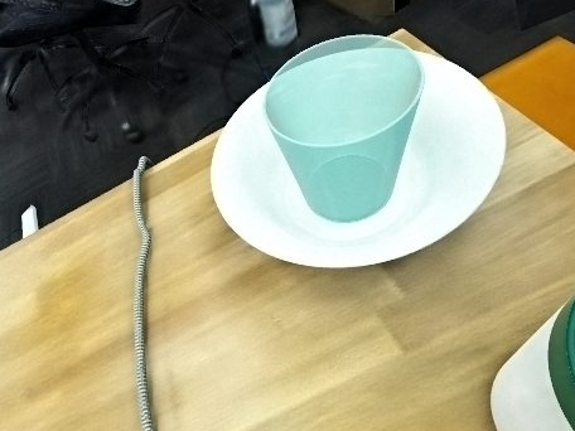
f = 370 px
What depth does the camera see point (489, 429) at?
178 mm.
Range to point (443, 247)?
233 mm.
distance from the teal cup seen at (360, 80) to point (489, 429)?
192 mm.
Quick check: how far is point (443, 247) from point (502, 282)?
34 mm.
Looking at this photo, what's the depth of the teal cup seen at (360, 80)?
231 mm.
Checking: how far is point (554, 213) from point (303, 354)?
161 mm.
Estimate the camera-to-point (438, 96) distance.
243 mm.
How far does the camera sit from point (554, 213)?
233 mm.
